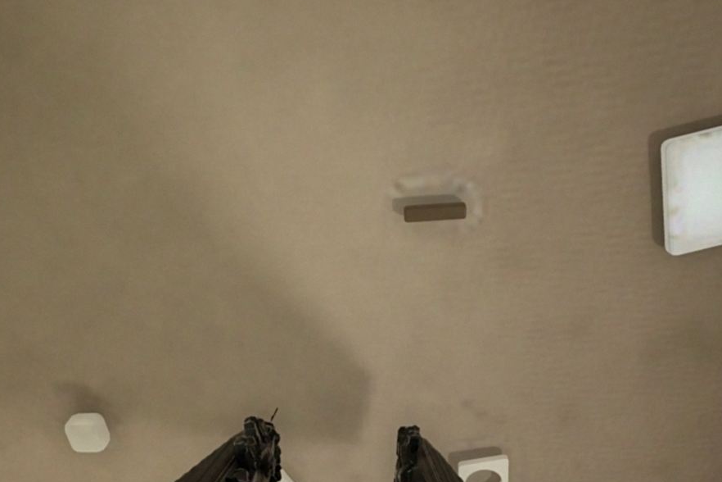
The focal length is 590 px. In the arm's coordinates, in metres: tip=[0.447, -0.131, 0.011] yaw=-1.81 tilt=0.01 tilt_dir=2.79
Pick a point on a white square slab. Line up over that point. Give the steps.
White square slab: pixel (699, 165)
Spot straight below the gripper: (339, 421)
Offset right in the image ≈ 0.046 m
Offset up in the image ≈ 0.050 m
Image right, in the arm's axes = (cos(yaw), sin(yaw)) = (cos(-1.81), sin(-1.81)) = (-0.237, -0.972)
Image up, in the arm's axes = (-sin(yaw), cos(yaw)) = (0.972, -0.237)
Move = offset right · image right + offset up · image up = 0.046 · (-0.237, -0.972) + 0.050 · (0.972, -0.237) = (0.038, -0.057) m
Target = tip + move = (0.447, -0.131) + (0.038, -0.057) = (0.485, -0.188) m
Distance to move = √(0.038² + (-0.057)²) = 0.069 m
Lined up before the move (within 0.02 m)? 0.069 ≥ 0.02, so no
